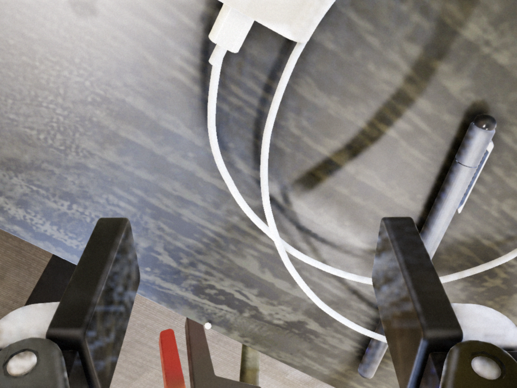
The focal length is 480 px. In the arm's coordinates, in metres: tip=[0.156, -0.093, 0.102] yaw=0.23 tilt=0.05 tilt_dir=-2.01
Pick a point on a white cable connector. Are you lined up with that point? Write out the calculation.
White cable connector: pixel (234, 35)
Where the gripper would land: (262, 123)
Error right in the picture ≈ -0.009 m
Error up in the picture ≈ 0.037 m
Picture right, in the arm's axes = (cos(yaw), sin(yaw)) = (cos(0.23), sin(0.23)) = (0.974, 0.228)
Picture up, in the arm's axes = (-sin(yaw), cos(yaw)) = (-0.228, 0.974)
Move = error right × picture right + error up × picture up = -0.009 × (0.974, 0.228) + 0.037 × (-0.228, 0.974) = (-0.017, 0.034) m
New position = tip + move = (0.156, -0.093) + (-0.017, 0.034) = (0.139, -0.059) m
Length of the move = √((-0.017)² + 0.034²) = 0.038 m
Lined up (within 0.02 m)? 0.038 ≥ 0.02, so no
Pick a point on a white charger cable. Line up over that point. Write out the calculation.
White charger cable: pixel (290, 249)
Where the gripper would land: (262, 123)
Error right in the picture ≈ 0.013 m
Error up in the picture ≈ -0.051 m
Picture right, in the arm's axes = (cos(yaw), sin(yaw)) = (cos(0.23), sin(0.23)) = (0.974, 0.228)
Picture up, in the arm's axes = (-sin(yaw), cos(yaw)) = (-0.228, 0.974)
Move = error right × picture right + error up × picture up = 0.013 × (0.974, 0.228) + (-0.051) × (-0.228, 0.974) = (0.024, -0.047) m
New position = tip + move = (0.156, -0.093) + (0.024, -0.047) = (0.180, -0.140) m
Length of the move = √(0.024² + (-0.047)²) = 0.053 m
Lined up before the move (within 0.02 m)? 0.053 ≥ 0.02, so no
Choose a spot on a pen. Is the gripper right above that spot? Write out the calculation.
Pen: pixel (471, 142)
Where the gripper would land: (262, 123)
Error right in the picture ≈ 0.075 m
Error up in the picture ≈ -0.002 m
Picture right, in the arm's axes = (cos(yaw), sin(yaw)) = (cos(0.23), sin(0.23)) = (0.974, 0.228)
Picture up, in the arm's axes = (-sin(yaw), cos(yaw)) = (-0.228, 0.974)
Move = error right × picture right + error up × picture up = 0.075 × (0.974, 0.228) + (-0.002) × (-0.228, 0.974) = (0.074, 0.015) m
New position = tip + move = (0.156, -0.093) + (0.074, 0.015) = (0.230, -0.078) m
Length of the move = √(0.074² + 0.015²) = 0.076 m
Lined up (within 0.02 m)? 0.076 ≥ 0.02, so no
